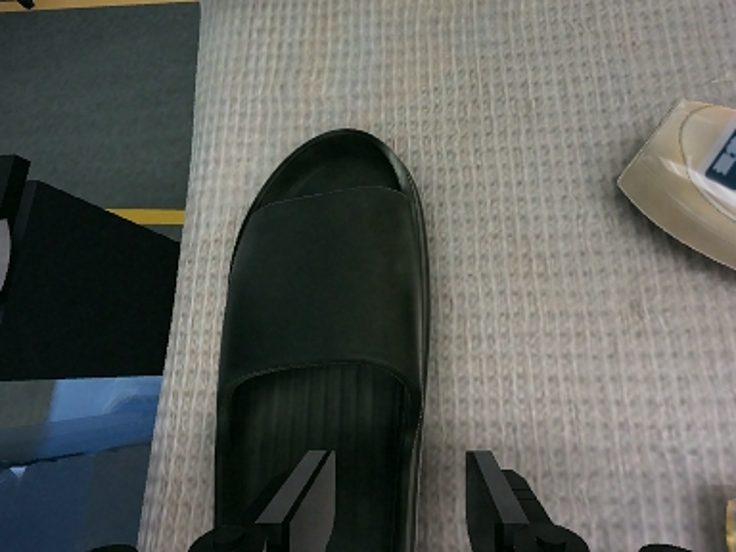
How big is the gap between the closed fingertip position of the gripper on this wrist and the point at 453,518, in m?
0.112

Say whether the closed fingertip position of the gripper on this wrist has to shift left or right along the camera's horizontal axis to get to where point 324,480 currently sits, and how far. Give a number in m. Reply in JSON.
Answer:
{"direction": "left", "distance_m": 0.019}

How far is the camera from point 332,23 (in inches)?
10.87

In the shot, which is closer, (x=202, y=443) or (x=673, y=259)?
(x=673, y=259)

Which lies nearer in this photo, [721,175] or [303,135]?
[721,175]

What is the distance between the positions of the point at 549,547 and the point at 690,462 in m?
0.175

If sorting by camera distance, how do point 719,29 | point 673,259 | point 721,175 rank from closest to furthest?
point 721,175 < point 673,259 < point 719,29

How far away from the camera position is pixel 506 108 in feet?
0.755

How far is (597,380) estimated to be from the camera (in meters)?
0.183

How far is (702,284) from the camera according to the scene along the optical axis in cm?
18.1

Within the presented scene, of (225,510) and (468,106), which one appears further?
(468,106)

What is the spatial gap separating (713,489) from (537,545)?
0.181m

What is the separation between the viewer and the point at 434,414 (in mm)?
200

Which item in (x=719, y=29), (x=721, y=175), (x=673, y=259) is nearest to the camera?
(x=721, y=175)

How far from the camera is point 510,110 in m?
0.229

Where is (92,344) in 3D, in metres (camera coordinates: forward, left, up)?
(0.340, 0.222, -0.056)

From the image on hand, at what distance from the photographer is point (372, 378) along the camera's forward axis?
19.6 centimetres

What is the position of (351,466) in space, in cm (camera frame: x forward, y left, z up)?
(18.8, 0.7, -9.4)

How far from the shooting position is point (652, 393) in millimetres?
176

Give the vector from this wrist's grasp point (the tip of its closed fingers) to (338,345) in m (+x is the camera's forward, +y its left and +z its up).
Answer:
(0.055, 0.020, 0.031)

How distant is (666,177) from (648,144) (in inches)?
0.73

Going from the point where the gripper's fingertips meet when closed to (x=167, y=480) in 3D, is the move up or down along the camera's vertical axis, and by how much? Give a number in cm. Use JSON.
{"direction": "down", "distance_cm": 5.5}

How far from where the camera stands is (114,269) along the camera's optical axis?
1.182 ft

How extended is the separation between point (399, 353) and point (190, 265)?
164mm

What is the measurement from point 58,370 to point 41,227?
107 millimetres

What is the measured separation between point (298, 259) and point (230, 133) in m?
0.143

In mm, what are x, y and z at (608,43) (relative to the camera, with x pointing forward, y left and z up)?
(225, -157, 152)
